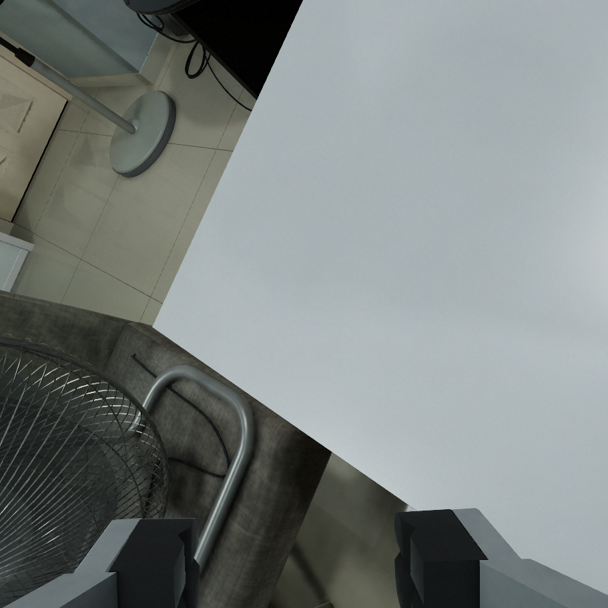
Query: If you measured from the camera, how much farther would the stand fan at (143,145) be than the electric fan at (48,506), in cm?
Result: 132
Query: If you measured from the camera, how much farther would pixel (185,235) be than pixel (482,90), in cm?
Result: 134
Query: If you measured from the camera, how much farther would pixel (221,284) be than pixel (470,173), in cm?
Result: 8
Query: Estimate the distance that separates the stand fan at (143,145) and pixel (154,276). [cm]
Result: 61
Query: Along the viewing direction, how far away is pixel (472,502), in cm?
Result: 18
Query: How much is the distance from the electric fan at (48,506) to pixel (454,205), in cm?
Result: 53
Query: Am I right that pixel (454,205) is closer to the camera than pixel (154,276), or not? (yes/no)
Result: yes
